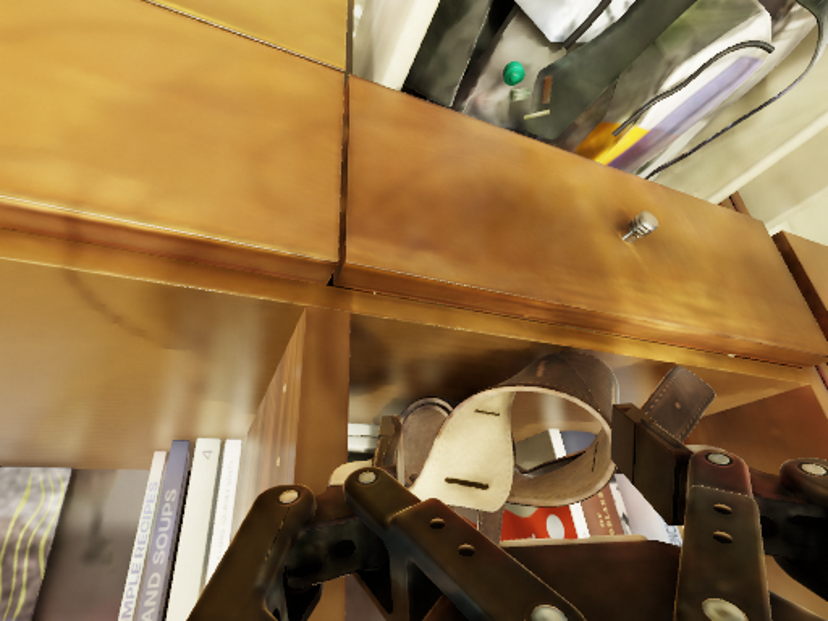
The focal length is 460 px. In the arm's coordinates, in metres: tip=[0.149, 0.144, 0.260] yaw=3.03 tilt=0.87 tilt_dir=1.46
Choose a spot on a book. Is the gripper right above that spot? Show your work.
Book: at (193, 540)
Where the gripper would land: (443, 29)
Error right in the picture ≈ -0.196 m
Error up in the picture ≈ -0.191 m
Picture right, in the arm's axes = (cos(yaw), sin(yaw)) = (cos(3.03), sin(3.03)) = (-0.994, 0.111)
Picture up, in the arm's axes = (-sin(yaw), cos(yaw)) = (-0.111, -0.994)
Move = error right * picture right + error up * picture up = -0.196 * (-0.994, 0.111) + (-0.191) * (-0.111, -0.994) = (0.216, 0.168) m
Goal = tip + move = (0.149, 0.144) + (0.216, 0.168) = (0.365, 0.312) m
Length of the move = sqrt(0.216^2 + 0.168^2) = 0.274 m
Lined up (within 0.02 m)? 0.274 >= 0.02, so no
